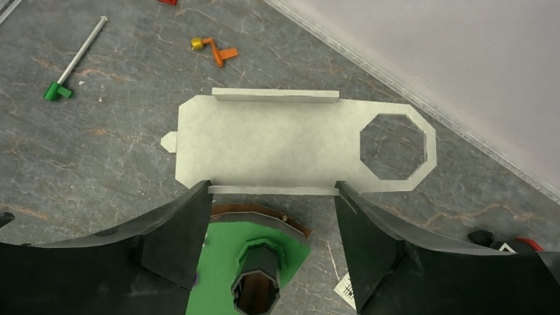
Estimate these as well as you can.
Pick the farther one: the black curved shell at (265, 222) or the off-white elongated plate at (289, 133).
the black curved shell
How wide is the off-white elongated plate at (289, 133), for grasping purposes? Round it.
0.06 m
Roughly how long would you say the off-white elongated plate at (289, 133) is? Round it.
0.18 m
